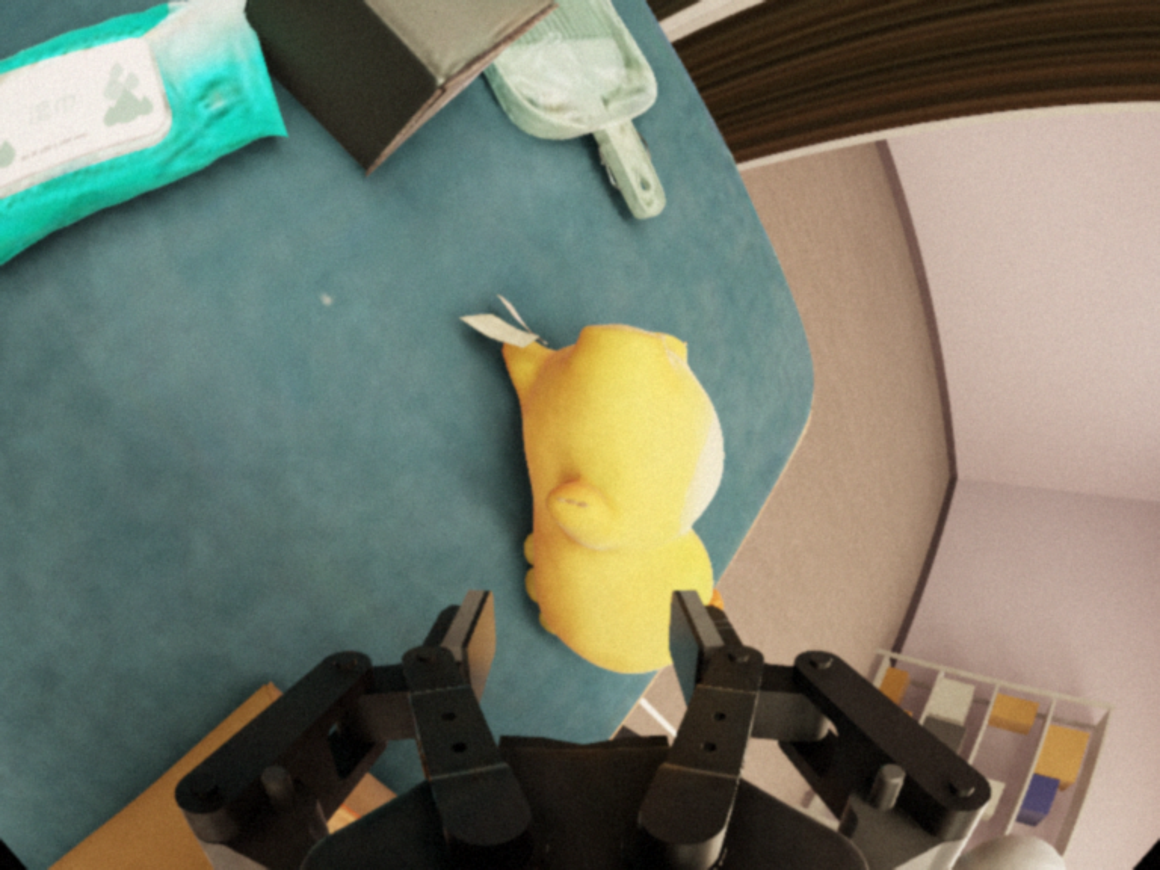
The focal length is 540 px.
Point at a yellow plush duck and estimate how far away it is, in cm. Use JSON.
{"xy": [600, 490], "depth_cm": 24.1}
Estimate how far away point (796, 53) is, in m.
0.84
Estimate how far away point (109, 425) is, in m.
0.18
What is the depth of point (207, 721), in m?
0.21
